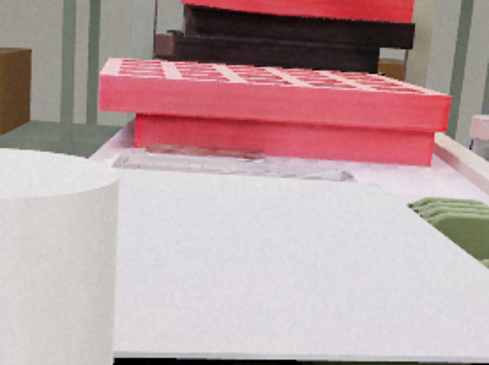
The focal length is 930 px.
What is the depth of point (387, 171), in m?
1.001
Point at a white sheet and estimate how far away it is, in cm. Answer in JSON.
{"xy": [283, 260], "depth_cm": 37.5}
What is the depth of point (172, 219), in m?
0.436
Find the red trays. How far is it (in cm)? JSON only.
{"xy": [233, 87], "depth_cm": 102.6}
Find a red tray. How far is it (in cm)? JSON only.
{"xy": [288, 143], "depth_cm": 105.1}
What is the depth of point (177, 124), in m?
1.051
